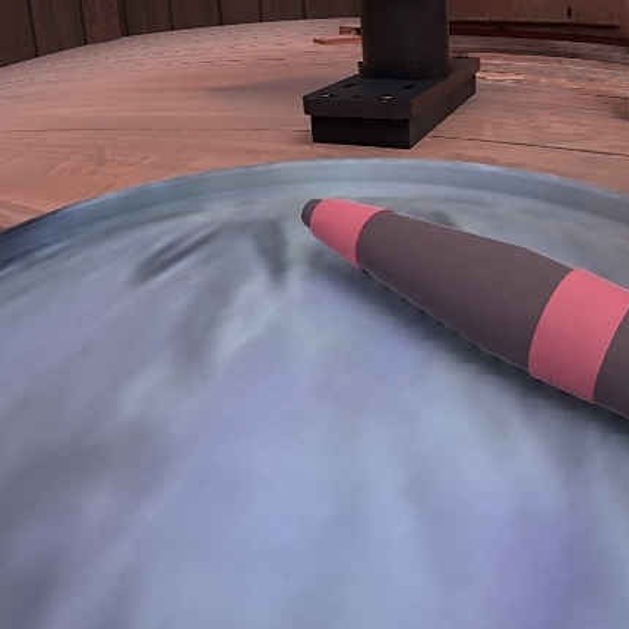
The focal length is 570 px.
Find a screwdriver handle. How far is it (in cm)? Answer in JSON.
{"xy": [610, 344], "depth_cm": 10.5}
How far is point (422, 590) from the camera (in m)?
0.082
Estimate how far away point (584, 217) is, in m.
0.211
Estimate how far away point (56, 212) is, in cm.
23.5
